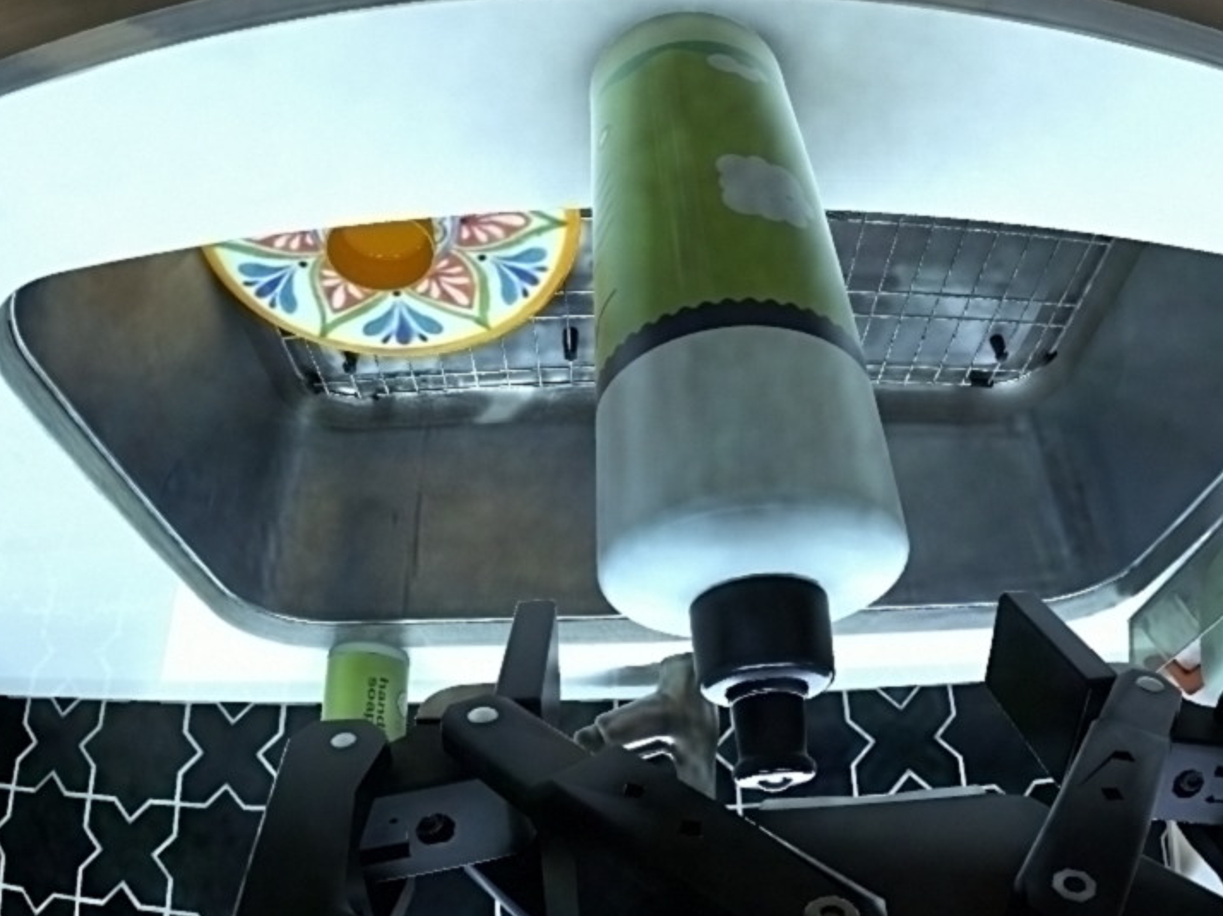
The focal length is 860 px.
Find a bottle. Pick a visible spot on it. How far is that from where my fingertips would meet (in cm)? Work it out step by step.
Where the fingertips would meet: at (773, 612), depth: about 17.2 cm
Bottle: at (763, 336), depth: about 15.5 cm
Forward = object depth - fingertip depth = 15.5 - 17.2 = -1.7 cm
Right of the fingertips: about -0.5 cm
Down from the fingertips: about -5.2 cm
Total distance = sqrt(forward^2 + right^2 + down^2) = sqrt((-1.7)^2 + (-0.5)^2 + (-5.2)^2) = 5.5 cm
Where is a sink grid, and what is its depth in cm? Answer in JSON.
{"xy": [999, 355], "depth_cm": 67.6}
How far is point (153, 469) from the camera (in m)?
0.498
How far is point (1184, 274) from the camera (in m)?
0.493
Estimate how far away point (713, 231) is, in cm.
16.9
